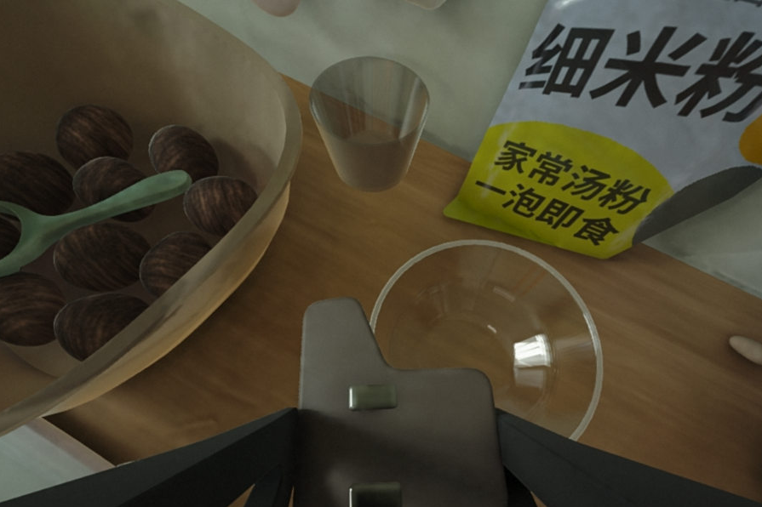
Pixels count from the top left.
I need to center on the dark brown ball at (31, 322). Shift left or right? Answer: left
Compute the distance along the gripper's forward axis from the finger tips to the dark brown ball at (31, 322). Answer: approximately 109 millimeters
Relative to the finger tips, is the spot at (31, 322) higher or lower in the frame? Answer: higher
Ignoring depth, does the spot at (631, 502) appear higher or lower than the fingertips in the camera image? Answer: lower
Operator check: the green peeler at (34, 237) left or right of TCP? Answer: left
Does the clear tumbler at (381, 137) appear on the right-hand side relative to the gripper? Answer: no
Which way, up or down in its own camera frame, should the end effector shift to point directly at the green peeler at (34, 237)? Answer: up
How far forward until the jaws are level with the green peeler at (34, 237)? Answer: approximately 132 millimeters
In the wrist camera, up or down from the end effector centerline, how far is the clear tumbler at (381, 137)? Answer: up: 112 millimeters
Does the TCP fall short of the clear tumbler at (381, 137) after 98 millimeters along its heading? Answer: yes
